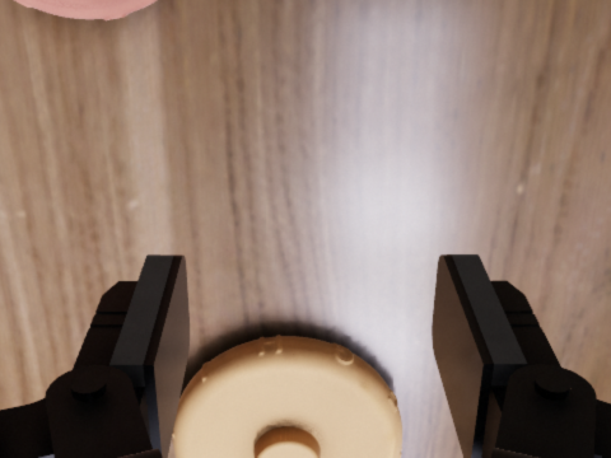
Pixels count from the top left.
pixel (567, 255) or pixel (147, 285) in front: pixel (147, 285)
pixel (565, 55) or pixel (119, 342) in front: pixel (119, 342)
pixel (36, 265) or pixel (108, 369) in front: pixel (108, 369)
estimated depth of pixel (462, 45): 283 millimeters
